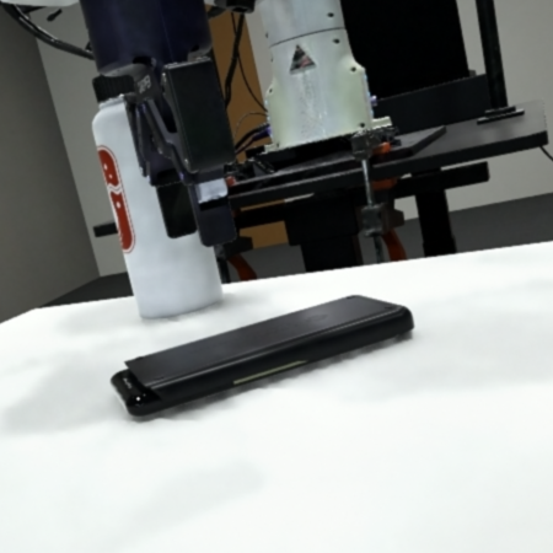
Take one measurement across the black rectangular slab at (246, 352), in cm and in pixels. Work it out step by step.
True size ≈ 18.3 cm
Endpoints: (141, 383), (405, 306)
Apparent size = √((405 - 141)² + (383 - 306)²) = 275 px
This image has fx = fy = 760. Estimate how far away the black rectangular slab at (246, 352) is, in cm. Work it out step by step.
Depth = focal length × true size / apparent size = 760 × 18.3 / 275 = 50.6 cm
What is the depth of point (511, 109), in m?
1.212
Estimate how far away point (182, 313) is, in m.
0.743
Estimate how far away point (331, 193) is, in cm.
103.3
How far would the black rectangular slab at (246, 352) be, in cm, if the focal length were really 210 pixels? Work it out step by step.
Depth = focal length × true size / apparent size = 210 × 18.3 / 275 = 14.0 cm
